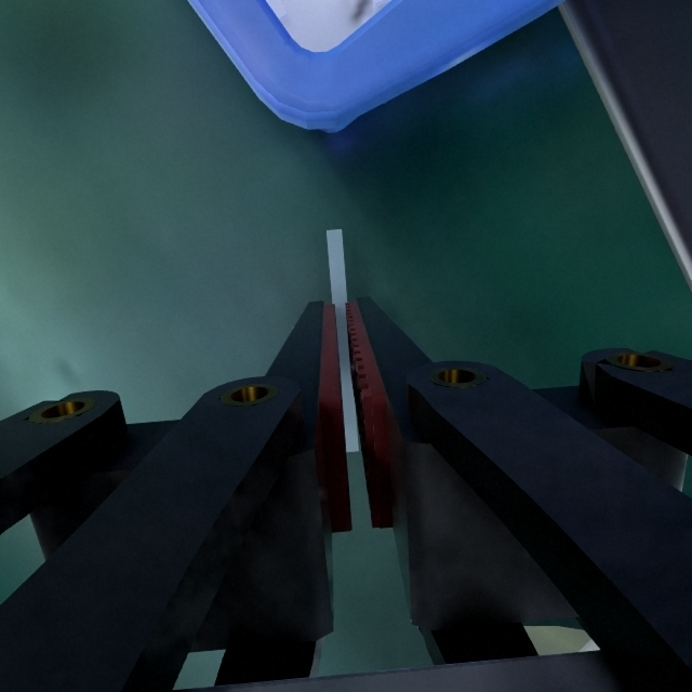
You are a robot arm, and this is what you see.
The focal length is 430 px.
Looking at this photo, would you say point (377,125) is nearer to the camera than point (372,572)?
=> yes
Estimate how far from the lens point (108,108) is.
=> around 0.137 m
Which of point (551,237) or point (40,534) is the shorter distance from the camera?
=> point (40,534)
